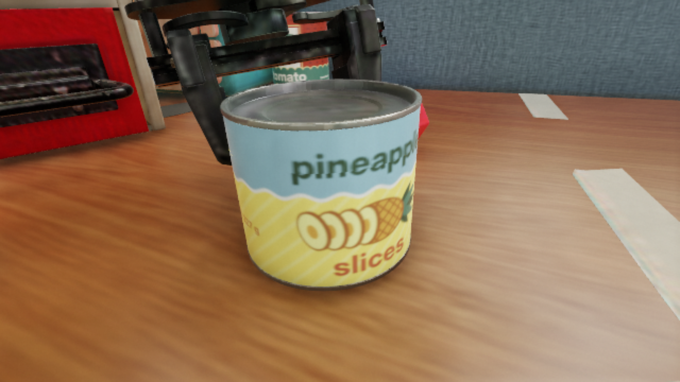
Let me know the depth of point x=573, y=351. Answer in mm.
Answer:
~91 mm
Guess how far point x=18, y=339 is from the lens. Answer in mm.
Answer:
~99 mm
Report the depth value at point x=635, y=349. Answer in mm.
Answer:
~91 mm
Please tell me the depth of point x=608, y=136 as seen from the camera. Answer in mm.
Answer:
~240 mm
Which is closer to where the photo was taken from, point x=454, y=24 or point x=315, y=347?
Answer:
Point x=315, y=347
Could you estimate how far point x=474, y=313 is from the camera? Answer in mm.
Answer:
~103 mm
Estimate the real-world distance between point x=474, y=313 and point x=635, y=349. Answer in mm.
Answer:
~40 mm
